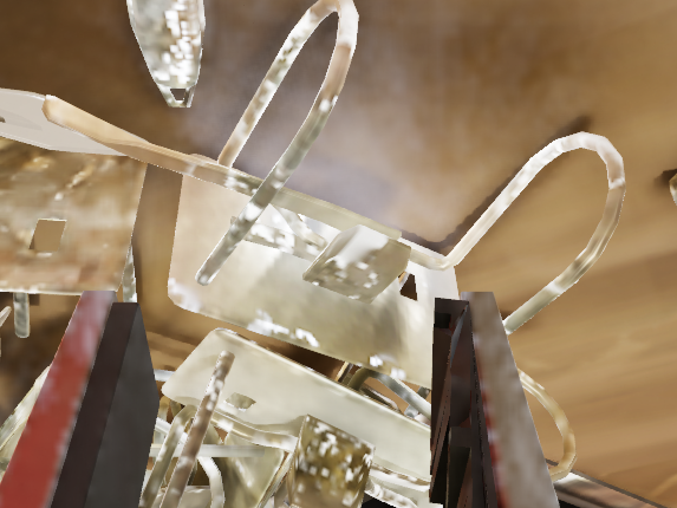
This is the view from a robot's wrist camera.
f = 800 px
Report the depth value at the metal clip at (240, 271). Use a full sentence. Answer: In this image, the depth of the metal clip at (240, 271) is roughly 21.0 cm.
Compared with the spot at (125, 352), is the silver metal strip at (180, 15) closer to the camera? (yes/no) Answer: no
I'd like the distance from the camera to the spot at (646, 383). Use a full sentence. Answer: The camera is separated from the spot at (646, 383) by 33.4 cm.
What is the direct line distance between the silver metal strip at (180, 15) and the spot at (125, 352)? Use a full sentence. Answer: Between the silver metal strip at (180, 15) and the spot at (125, 352), the distance is 12.3 cm.
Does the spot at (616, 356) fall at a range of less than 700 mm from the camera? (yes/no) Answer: yes
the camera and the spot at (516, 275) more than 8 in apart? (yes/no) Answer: yes
